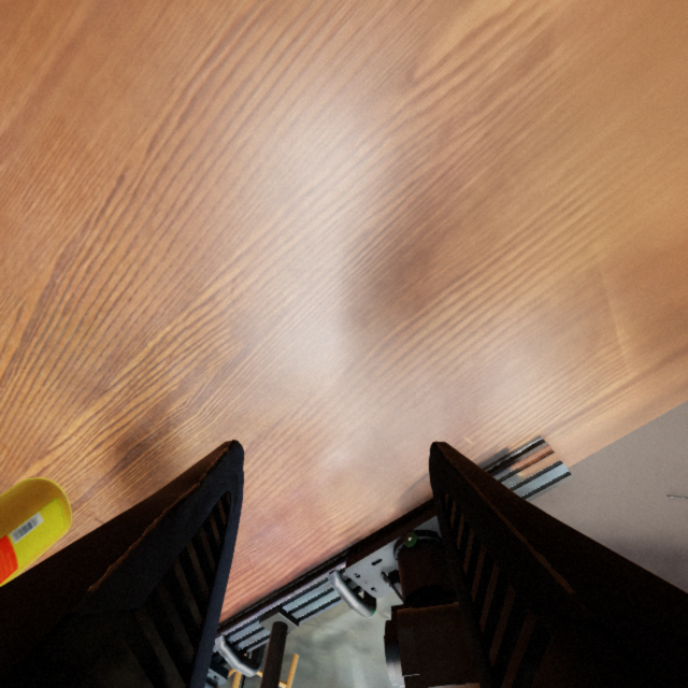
What's the depth of point (374, 604) in this frame in cm?
41.6 centimeters.
What's the camera depth reading for point (69, 434) in cm?
37.2 centimeters.
What's the z-distance of point (401, 43) from the camera in cm?
23.7 centimeters.
Which one is more in the foreground, point (545, 306) or point (280, 642)?
Point (545, 306).
What's the camera depth reading for point (640, 188) in cm?
26.3 centimeters.
Give me the range from the camera to point (120, 63). I need it in cm.
24.8 centimeters.
what's the real distance point (545, 306) to point (69, 434)
I need it in cm.
57.6 centimeters.
